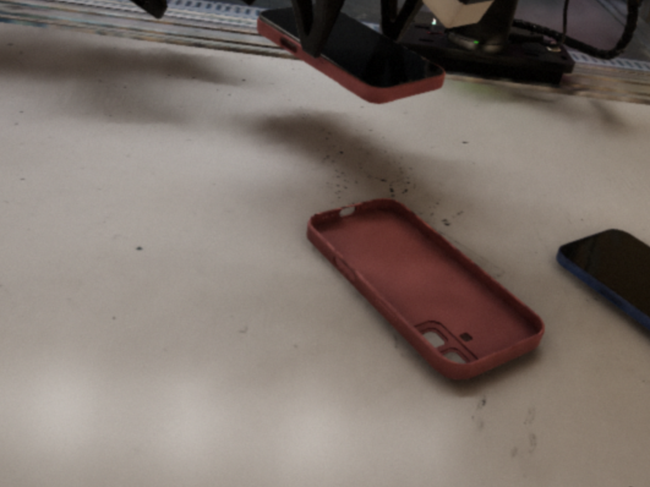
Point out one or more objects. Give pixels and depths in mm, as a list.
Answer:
- black phone (367, 50): 509 mm

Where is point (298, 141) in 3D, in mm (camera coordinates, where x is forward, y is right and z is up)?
(548, -21, 80)

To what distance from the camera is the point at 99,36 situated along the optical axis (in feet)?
2.190

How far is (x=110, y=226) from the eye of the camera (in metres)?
0.428

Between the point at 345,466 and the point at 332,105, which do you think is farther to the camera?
the point at 332,105

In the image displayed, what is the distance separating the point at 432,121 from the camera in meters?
0.611

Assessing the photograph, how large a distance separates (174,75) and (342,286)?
30.6 centimetres

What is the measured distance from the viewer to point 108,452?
0.301 meters

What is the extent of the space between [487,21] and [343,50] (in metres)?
0.242

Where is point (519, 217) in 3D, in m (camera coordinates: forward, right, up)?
(0.499, 0.139, 0.019)

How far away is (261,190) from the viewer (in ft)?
1.586

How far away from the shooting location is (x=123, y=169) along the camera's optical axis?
0.482 metres

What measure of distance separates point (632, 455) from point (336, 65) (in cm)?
30.3

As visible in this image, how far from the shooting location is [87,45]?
64.5 centimetres

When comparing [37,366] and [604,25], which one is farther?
[604,25]

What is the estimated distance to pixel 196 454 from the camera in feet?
1.001

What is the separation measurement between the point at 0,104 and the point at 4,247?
0.183 metres

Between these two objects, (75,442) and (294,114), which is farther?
(294,114)
